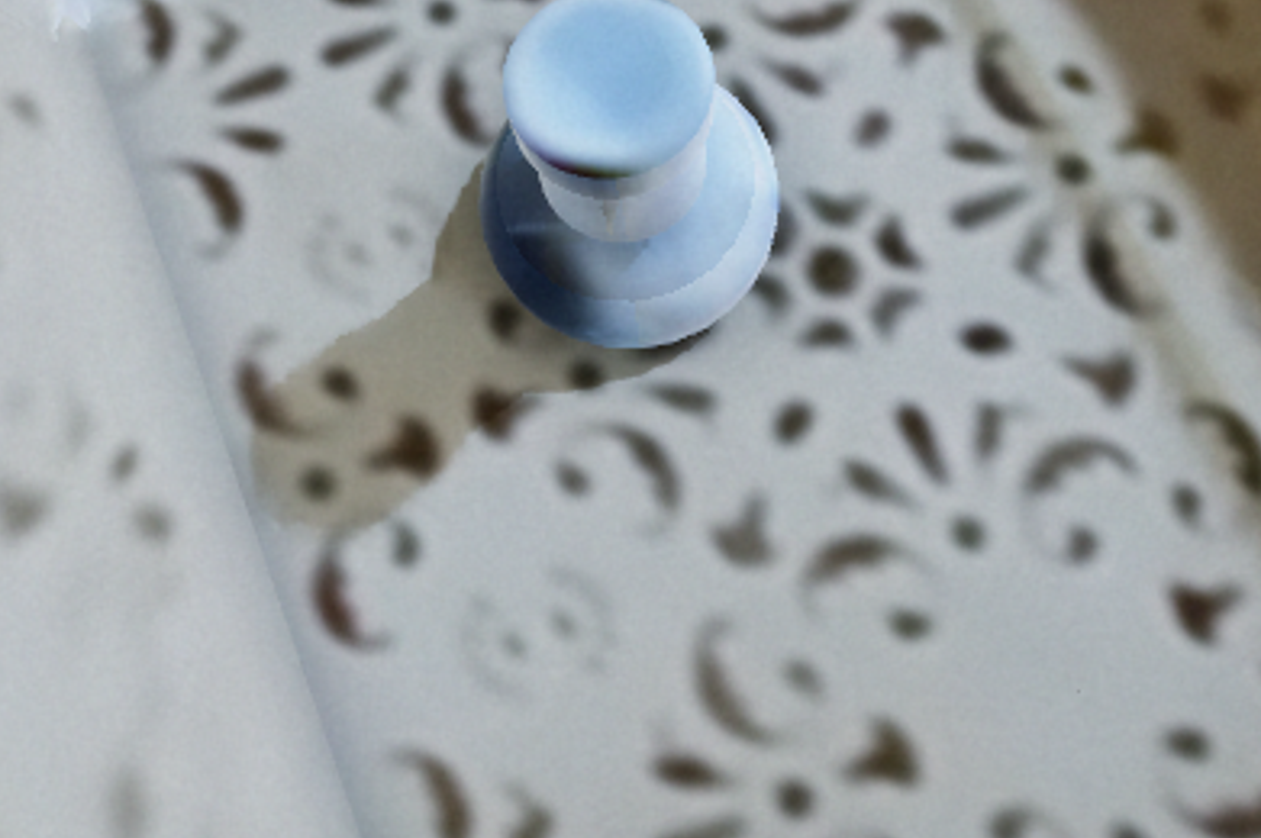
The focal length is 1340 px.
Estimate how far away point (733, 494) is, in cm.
14.4
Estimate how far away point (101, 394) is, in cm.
13.0
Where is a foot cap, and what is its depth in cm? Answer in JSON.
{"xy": [643, 146], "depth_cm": 11.9}
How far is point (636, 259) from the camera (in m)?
0.139
